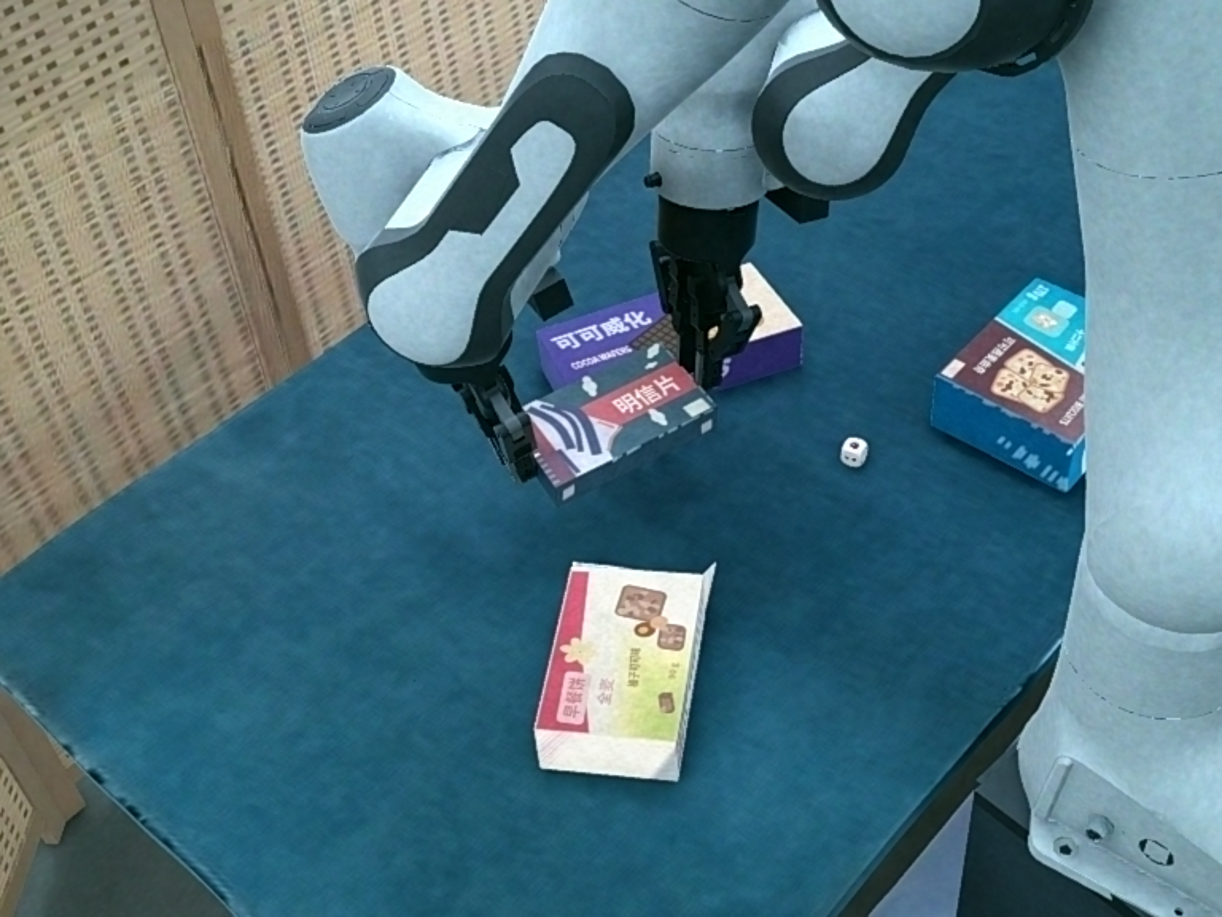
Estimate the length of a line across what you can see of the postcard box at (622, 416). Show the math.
Physical size ≈ 14.2 cm
Edge pixels: (536, 459), (693, 382)
Size in pixels = √((693 - 536)² + (459 - 382)²) = 175 px
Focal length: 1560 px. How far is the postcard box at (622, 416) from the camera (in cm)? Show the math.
Depth = focal length × physical size / size in pixels = 1560 × 14.2 / 175 = 126.6 cm
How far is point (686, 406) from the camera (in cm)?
122.3
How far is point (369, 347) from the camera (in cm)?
147.3
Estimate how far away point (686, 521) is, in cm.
128.5
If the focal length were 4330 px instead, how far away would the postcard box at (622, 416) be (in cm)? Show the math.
Depth = focal length × physical size / size in pixels = 4330 × 14.2 / 175 = 351.3 cm
